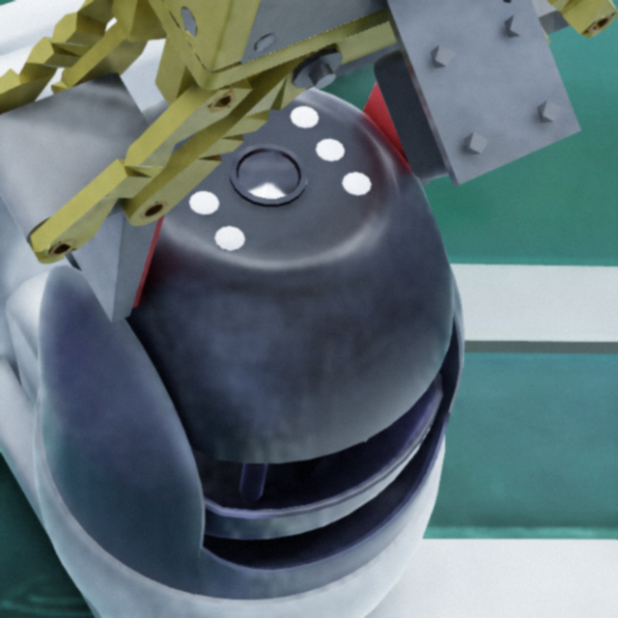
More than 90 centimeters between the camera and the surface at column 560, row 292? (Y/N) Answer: N
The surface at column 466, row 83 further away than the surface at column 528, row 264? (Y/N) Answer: N
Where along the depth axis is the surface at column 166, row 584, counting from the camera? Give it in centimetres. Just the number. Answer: 46.0
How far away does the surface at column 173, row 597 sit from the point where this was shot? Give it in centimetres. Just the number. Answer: 46.0
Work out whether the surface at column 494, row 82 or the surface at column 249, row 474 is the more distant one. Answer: surface at column 249, row 474
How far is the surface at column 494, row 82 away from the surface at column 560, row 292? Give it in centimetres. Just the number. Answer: 34.9
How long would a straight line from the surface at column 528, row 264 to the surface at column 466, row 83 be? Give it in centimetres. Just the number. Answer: 36.9
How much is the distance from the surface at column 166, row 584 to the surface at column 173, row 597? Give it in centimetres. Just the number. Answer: 0.4
